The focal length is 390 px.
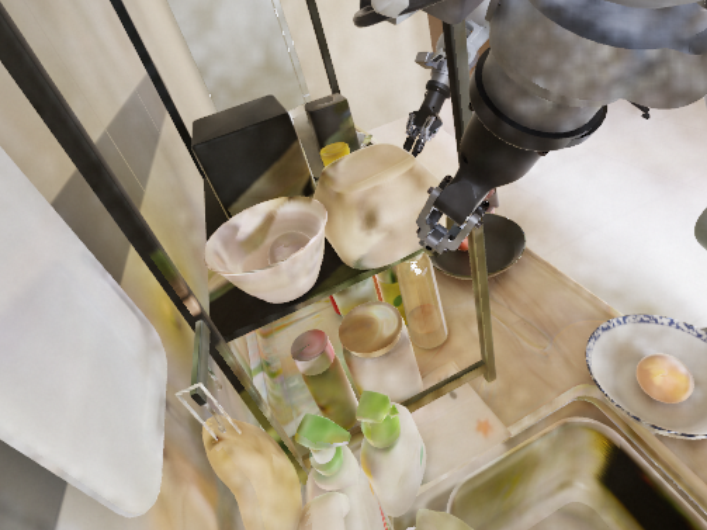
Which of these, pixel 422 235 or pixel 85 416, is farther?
pixel 422 235

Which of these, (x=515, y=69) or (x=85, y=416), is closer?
(x=515, y=69)

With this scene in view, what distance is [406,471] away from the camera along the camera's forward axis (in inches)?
20.37

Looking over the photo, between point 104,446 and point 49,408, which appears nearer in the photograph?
point 49,408

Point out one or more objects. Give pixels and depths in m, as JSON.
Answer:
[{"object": "white plastic container", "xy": [352, 515], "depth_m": 0.404}, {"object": "white dish soap bottle", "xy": [384, 454], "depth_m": 0.488}]

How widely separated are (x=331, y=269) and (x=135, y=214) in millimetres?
215

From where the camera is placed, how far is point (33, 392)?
19.8cm

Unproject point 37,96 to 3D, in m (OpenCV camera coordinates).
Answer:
(-0.205, -0.112, 0.255)

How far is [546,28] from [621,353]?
2.014ft

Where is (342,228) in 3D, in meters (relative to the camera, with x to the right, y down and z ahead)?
(-0.010, -0.043, 0.422)

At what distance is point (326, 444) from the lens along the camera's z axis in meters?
0.380

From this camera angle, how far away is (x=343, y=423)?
637 mm

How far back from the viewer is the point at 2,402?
180mm

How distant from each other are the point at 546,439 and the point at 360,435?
10.85 inches

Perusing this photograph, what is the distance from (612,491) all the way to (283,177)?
0.691m

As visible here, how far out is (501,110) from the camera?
18.4 centimetres

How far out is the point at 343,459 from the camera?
0.425m

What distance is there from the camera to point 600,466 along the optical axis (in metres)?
0.636
